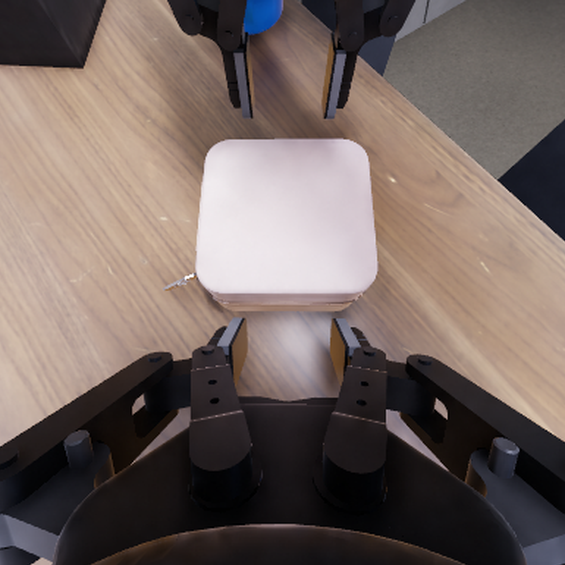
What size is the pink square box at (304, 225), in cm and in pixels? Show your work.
True size ≈ 9.6 cm
Edge pixels: (198, 225), (373, 225)
Size in the image = 373 - 198 = 175 px
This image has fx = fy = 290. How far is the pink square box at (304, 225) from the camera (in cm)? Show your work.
Depth = focal length × true size / size in the image = 290 × 9.6 / 175 = 15.9 cm
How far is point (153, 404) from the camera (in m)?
0.105
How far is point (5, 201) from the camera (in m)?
0.221
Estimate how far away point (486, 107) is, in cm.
132.7
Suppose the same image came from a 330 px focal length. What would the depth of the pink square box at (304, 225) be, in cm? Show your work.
Depth = focal length × true size / size in the image = 330 × 9.6 / 175 = 18.1 cm
